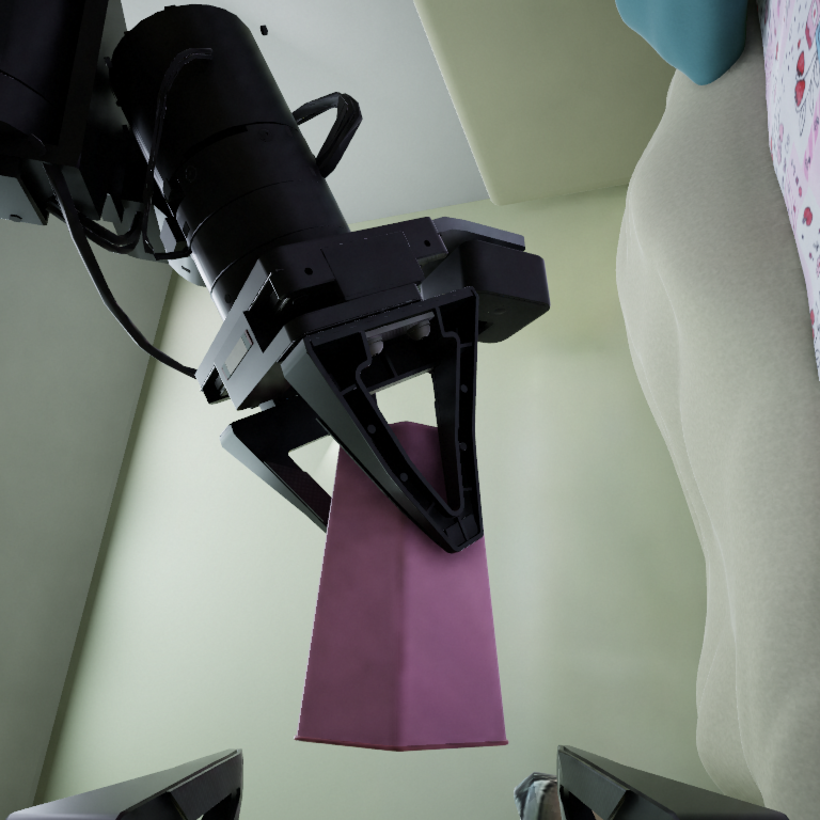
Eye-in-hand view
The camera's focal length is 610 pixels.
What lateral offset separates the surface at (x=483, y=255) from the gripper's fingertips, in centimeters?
3.1 to the right
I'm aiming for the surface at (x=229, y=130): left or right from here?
left
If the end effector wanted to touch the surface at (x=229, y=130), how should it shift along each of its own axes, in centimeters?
5.8 to the left, 20.1 up and 2.3 forward
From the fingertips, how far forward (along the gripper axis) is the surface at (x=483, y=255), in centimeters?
5.6
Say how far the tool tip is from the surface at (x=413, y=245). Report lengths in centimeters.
16.0
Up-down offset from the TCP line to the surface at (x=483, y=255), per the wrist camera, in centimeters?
16.8 up
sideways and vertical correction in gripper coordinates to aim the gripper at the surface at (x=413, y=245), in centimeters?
0.3 to the right and 16.0 up
